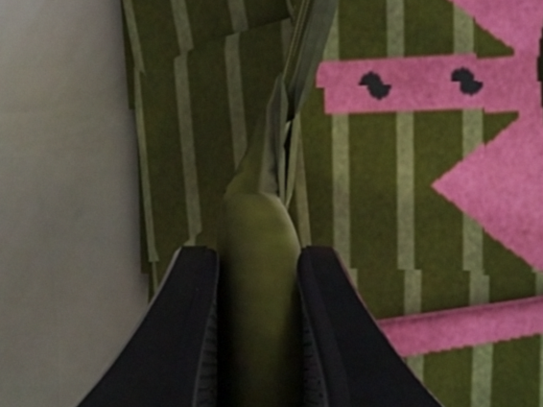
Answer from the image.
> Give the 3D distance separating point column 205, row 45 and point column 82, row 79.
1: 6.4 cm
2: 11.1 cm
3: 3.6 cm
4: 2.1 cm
1
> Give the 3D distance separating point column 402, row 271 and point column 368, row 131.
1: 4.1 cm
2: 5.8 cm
2
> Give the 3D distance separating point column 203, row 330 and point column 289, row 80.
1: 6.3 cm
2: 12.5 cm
1
